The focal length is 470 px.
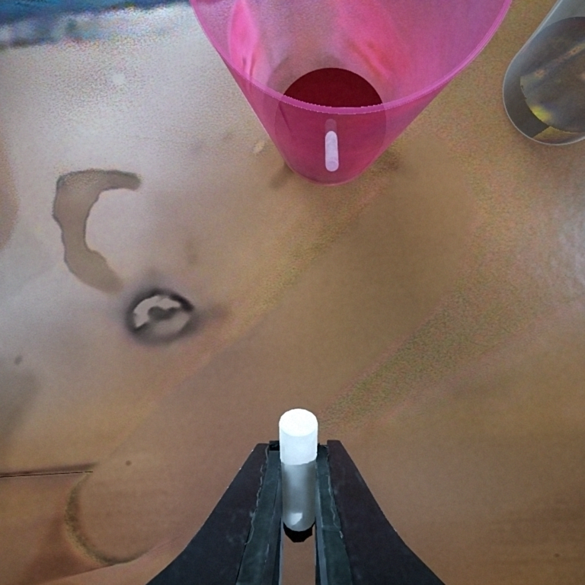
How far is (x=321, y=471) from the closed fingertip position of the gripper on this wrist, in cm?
1.8

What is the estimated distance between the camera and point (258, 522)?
63 millimetres

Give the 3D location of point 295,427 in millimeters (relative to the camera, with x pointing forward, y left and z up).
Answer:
(80, 0, -23)

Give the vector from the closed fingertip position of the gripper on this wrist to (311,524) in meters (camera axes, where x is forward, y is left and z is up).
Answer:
(-0.005, -0.002, -0.009)

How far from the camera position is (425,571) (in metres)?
0.05

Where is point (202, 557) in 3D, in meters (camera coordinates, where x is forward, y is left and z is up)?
(0.056, 0.011, -0.031)

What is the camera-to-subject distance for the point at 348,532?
6.0 cm

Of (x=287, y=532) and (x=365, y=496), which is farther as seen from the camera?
(x=287, y=532)

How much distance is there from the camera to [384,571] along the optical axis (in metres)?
0.05

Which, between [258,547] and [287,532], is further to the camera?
[287,532]

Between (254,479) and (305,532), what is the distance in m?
0.02

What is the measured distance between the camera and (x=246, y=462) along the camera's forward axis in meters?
0.08

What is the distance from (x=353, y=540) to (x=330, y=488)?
0.044 feet

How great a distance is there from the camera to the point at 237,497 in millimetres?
71

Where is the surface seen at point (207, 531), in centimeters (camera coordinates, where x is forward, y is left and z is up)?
(6.1, 1.1, -3.1)

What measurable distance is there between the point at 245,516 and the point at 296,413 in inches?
0.85

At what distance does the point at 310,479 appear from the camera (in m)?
0.08

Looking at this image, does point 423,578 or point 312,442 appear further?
point 312,442

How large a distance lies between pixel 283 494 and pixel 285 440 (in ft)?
0.05

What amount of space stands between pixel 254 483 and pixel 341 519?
18mm

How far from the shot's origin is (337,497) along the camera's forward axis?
2.71 inches

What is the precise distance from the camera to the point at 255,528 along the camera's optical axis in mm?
62

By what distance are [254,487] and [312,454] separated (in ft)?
0.04
